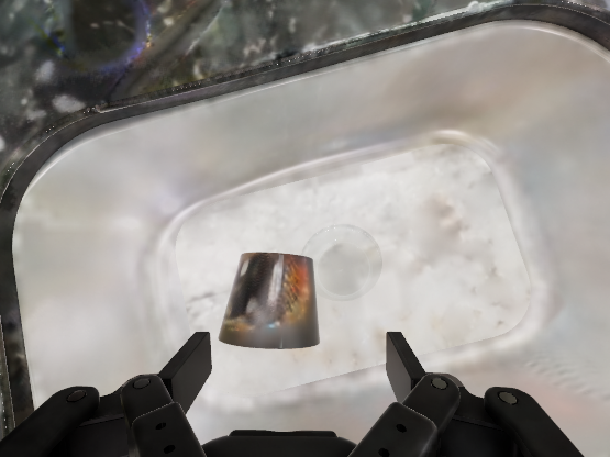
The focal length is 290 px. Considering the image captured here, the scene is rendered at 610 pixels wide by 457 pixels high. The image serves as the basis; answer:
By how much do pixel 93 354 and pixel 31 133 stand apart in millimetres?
179

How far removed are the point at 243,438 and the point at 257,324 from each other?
0.165 meters

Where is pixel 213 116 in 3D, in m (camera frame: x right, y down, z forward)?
(-0.071, -0.088, 0.231)

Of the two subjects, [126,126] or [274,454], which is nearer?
[274,454]

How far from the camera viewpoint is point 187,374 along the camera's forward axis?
120 millimetres

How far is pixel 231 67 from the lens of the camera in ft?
0.653

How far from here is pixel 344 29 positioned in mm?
197

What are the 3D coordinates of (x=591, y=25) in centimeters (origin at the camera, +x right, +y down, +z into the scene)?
(20.0, -14.1, 19.8)

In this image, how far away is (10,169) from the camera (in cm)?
20.2

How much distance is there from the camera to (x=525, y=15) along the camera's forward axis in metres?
0.207

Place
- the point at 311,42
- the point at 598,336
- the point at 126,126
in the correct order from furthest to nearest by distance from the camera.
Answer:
the point at 598,336 > the point at 126,126 > the point at 311,42

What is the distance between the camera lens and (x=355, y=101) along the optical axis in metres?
0.262

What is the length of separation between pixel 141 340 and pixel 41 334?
10.2 cm

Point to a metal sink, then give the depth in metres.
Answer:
[601,170], 0.240 metres

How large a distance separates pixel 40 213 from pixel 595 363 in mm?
468

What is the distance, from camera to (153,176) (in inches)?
11.15

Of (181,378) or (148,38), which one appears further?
(148,38)

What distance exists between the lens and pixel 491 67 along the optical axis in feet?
0.815
